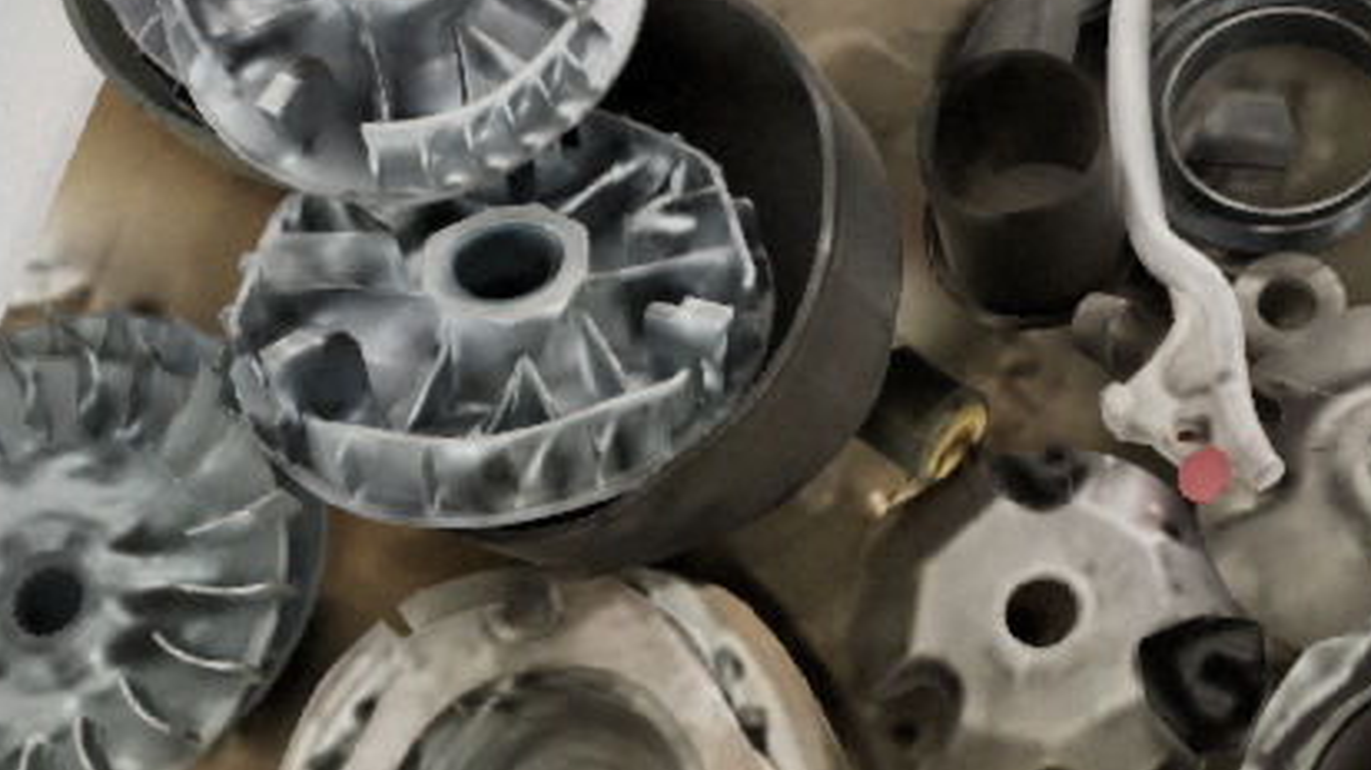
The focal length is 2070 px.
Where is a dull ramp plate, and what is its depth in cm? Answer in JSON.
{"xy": [1130, 705], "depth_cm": 43.2}
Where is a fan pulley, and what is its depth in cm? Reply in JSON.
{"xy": [81, 748], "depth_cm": 43.3}
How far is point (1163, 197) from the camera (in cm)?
47.5
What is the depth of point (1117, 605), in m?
0.44
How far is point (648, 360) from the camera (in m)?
0.45
